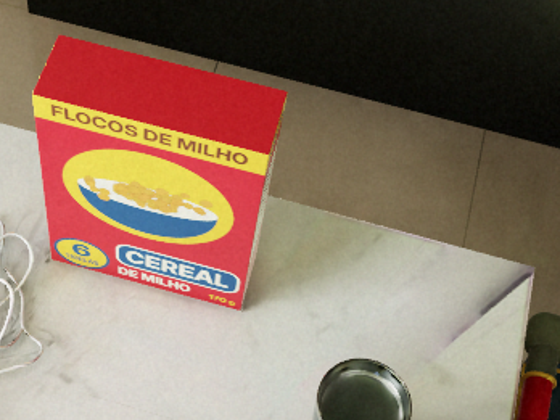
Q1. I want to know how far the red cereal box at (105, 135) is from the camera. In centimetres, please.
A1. It's about 101.8 centimetres away.

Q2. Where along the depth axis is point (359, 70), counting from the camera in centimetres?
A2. Its depth is about 247.1 centimetres.

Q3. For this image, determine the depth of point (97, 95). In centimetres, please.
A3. 99.7 centimetres or so.

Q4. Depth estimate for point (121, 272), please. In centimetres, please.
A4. Somewhere near 123.6 centimetres.

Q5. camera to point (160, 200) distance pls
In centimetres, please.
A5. That's 109.0 centimetres.

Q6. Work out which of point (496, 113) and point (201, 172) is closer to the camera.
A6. Point (201, 172) is closer.

